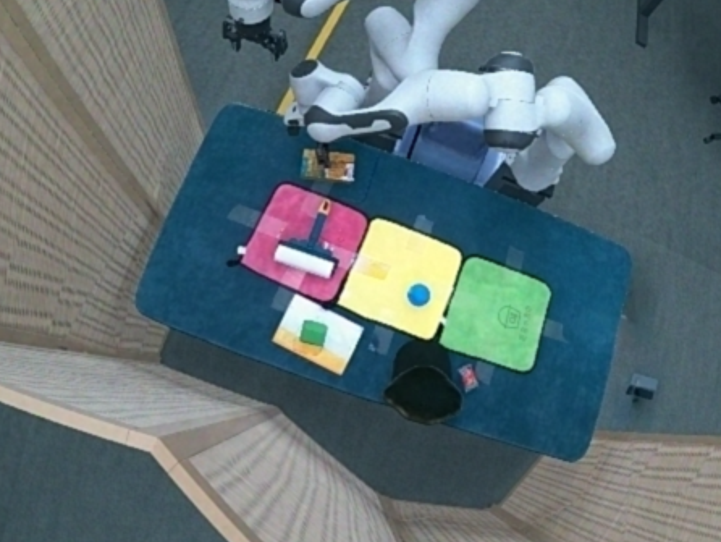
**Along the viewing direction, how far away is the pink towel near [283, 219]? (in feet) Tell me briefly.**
The camera is 4.8 feet from the pink towel near [283, 219].

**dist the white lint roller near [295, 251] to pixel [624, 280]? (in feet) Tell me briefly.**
About 3.4 feet apart.

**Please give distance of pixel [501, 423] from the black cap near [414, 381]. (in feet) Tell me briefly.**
Best guess: 1.0 feet.

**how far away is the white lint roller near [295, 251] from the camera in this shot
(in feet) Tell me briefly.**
4.6 feet or so.

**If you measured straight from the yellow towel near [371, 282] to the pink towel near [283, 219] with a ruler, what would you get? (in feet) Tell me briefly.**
roughly 1.0 feet

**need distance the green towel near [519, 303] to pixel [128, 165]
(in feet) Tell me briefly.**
I'd say 3.8 feet.

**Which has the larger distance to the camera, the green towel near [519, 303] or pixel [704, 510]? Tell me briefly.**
the green towel near [519, 303]

